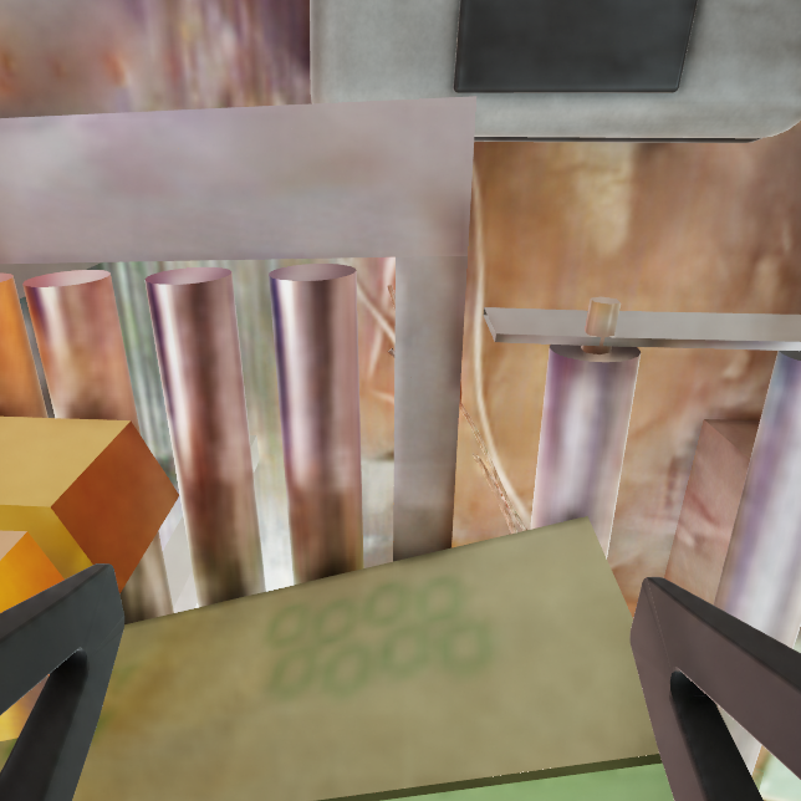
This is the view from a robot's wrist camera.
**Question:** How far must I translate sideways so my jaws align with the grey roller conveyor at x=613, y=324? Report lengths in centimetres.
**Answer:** right 7.2

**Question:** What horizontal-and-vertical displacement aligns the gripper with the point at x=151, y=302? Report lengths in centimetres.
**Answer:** left 7.2, up 1.9

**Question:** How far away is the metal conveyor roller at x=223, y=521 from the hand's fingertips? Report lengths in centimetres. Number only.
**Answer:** 13.0

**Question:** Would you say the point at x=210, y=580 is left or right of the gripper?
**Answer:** left

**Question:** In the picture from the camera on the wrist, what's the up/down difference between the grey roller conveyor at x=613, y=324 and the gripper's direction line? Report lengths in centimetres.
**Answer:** up 1.6

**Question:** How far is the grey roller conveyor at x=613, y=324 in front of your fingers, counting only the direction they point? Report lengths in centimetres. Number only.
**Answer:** 10.8

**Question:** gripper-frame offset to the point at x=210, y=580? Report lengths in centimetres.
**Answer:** left 5.9, down 8.6, forward 10.2

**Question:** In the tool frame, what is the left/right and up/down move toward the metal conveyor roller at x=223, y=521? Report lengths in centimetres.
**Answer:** left 5.2, down 6.0

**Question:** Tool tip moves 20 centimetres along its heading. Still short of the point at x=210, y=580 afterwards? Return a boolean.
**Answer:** False

